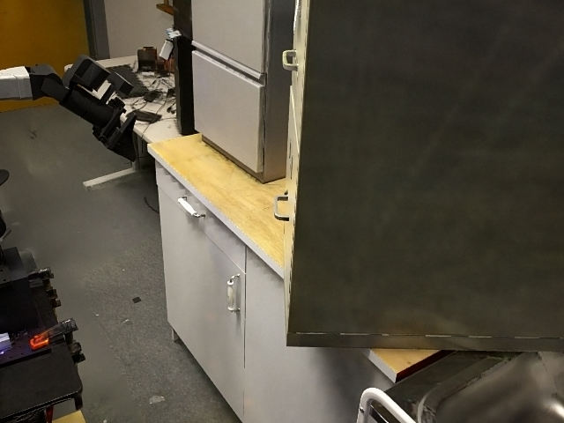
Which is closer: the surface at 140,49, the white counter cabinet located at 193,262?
the white counter cabinet located at 193,262
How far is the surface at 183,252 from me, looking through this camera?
2.08 meters
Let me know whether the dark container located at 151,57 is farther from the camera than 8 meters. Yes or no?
no
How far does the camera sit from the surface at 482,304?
1.18 meters
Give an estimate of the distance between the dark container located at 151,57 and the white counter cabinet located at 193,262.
1.60 meters
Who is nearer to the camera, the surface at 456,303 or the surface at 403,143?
the surface at 403,143
